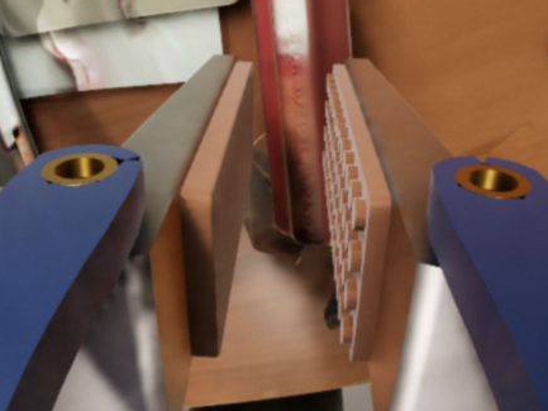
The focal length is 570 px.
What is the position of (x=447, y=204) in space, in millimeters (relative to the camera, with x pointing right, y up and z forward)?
(12, 0, 37)

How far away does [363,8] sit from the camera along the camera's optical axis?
0.129 m

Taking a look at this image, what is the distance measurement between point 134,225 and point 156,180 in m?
0.012

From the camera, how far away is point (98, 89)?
141 millimetres

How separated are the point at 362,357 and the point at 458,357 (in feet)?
0.057

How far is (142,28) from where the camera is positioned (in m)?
0.132

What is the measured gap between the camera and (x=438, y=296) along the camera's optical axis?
3.9cm

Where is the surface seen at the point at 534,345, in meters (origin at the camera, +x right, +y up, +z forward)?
(0.012, -0.007, 0.024)

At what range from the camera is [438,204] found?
3.8 cm

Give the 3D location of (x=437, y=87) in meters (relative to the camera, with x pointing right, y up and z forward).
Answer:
(0.042, 0.029, 0.138)

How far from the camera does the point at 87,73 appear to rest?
137mm

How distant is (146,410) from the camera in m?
0.046

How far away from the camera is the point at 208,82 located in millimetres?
80

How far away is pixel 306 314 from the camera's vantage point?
171 millimetres
